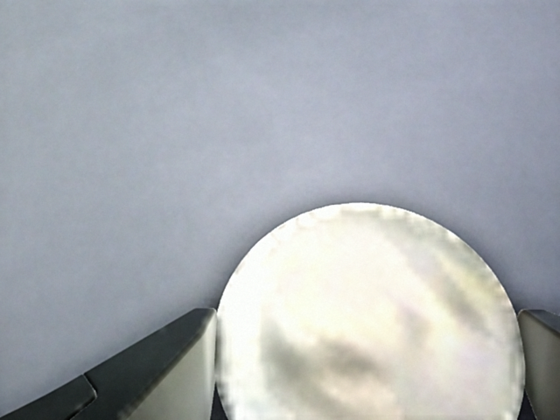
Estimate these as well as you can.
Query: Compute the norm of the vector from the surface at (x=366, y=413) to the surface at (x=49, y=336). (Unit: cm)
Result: 6.9 cm
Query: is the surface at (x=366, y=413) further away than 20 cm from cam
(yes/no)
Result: no
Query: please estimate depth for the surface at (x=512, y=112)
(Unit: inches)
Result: 5.8 in
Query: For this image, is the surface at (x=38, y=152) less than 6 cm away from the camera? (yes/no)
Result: no
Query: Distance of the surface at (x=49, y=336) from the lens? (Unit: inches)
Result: 4.8 in
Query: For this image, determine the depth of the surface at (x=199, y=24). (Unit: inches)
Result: 6.4 in
